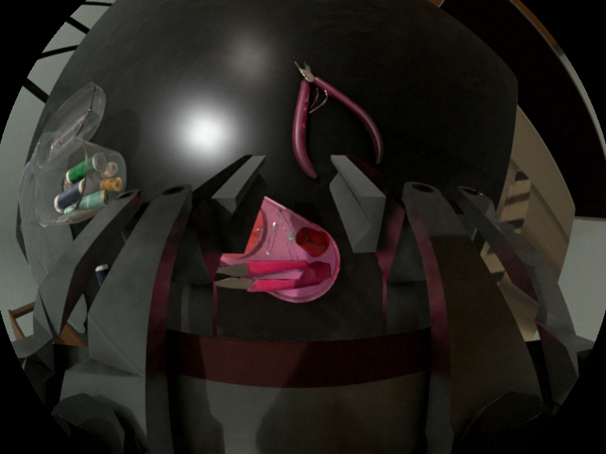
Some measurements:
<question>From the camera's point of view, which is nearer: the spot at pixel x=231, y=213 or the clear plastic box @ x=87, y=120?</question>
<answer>The spot at pixel x=231, y=213.</answer>
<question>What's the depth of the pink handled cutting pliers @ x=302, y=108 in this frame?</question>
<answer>6.0 inches.</answer>
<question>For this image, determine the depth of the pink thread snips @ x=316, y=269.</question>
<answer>6.5 inches.</answer>
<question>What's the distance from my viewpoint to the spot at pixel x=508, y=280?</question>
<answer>12.9 inches.</answer>
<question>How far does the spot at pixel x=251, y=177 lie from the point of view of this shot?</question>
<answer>3.0 inches.</answer>
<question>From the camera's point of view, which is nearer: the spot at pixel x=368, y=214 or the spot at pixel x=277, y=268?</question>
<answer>The spot at pixel x=368, y=214.</answer>
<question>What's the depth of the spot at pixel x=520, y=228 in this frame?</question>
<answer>12.5 inches.</answer>
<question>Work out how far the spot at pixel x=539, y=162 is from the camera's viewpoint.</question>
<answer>12.1 inches.</answer>
